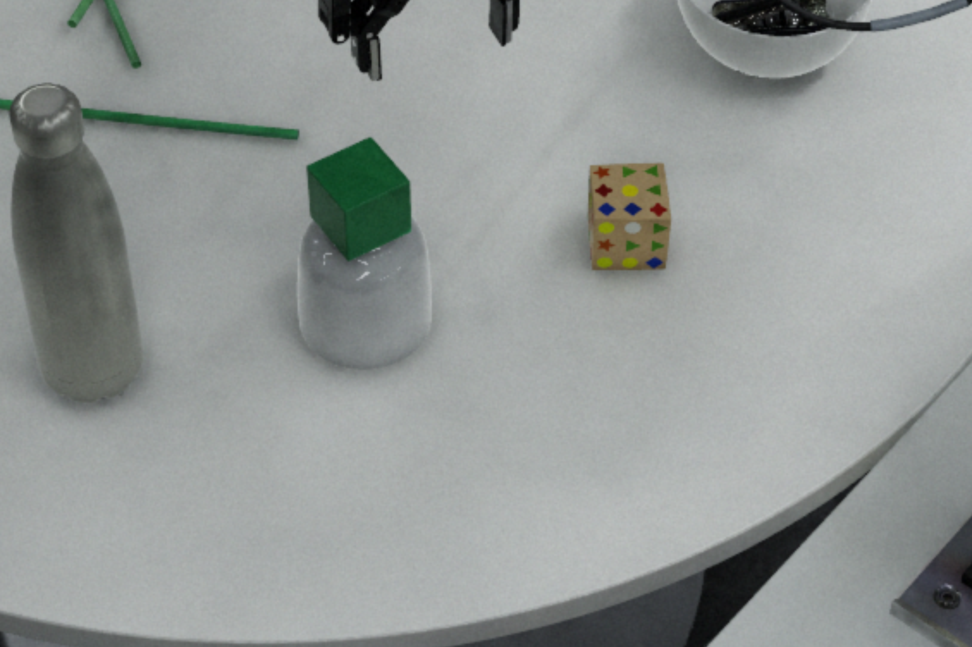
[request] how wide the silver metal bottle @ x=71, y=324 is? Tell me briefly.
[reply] The width of the silver metal bottle @ x=71, y=324 is 7 cm.
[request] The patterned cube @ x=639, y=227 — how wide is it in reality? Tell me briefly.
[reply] The patterned cube @ x=639, y=227 is roughly 6 cm across.
